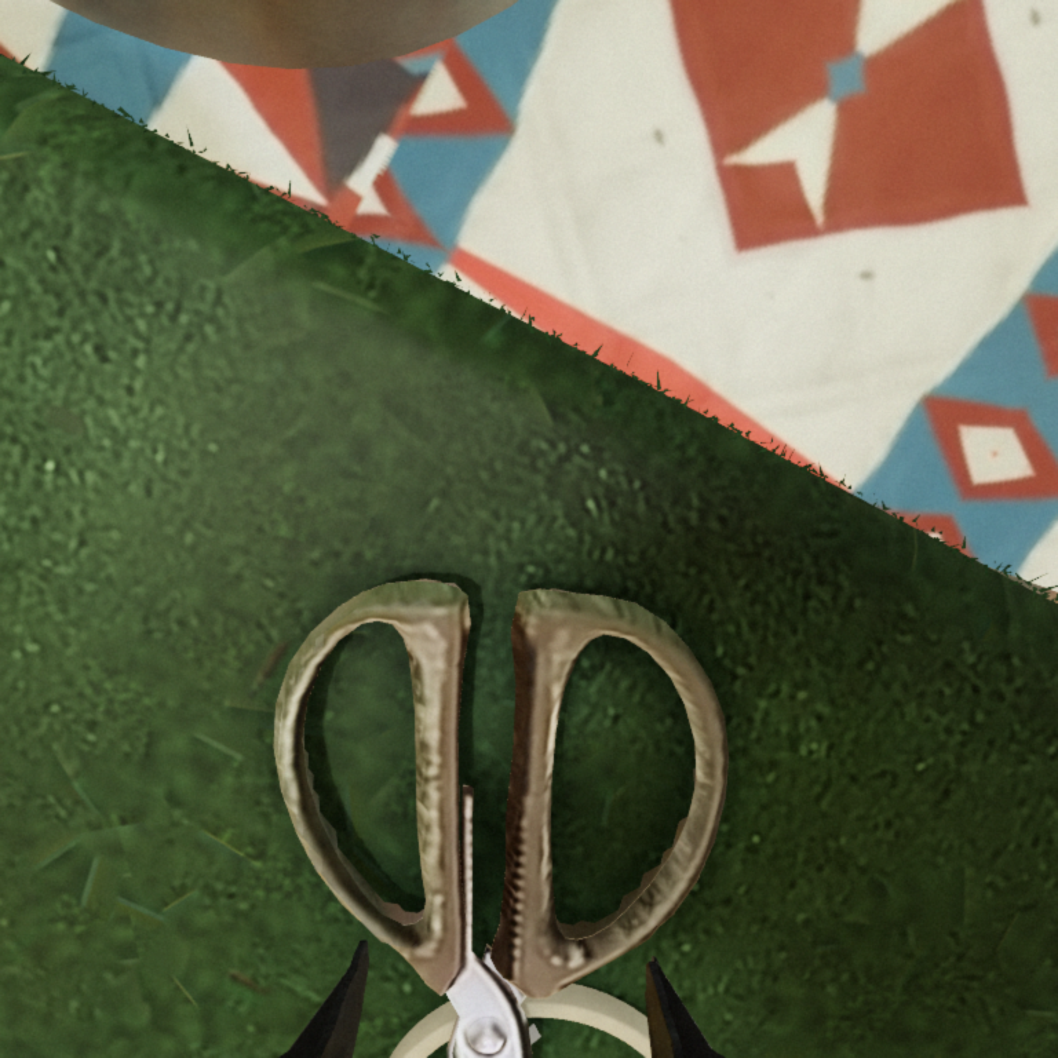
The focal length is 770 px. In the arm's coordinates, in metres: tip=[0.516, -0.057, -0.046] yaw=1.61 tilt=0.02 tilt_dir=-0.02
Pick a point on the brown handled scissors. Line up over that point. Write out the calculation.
Brown handled scissors: pixel (544, 670)
Going straight down, the gripper lands at: (508, 851)
Gap right in the picture ≈ 0.008 m
Gap up in the picture ≈ 0.046 m
Picture right, in the arm's axes = (cos(yaw), sin(yaw)) = (cos(1.61), sin(1.61)) = (-0.039, 0.999)
Picture up, in the arm's axes = (-sin(yaw), cos(yaw)) = (-0.999, -0.039)
Move = gap right · picture right + gap up · picture up = 0.008 · (-0.039, 0.999) + 0.046 · (-0.999, -0.039) = (-0.046, 0.006) m
New position = tip + move = (0.516, -0.057) + (-0.046, 0.006) = (0.470, -0.051) m
Length of the move = √((-0.046)² + 0.006²) = 0.046 m
Already lined up (within 0.02 m)? 0.046 ≥ 0.02, so no
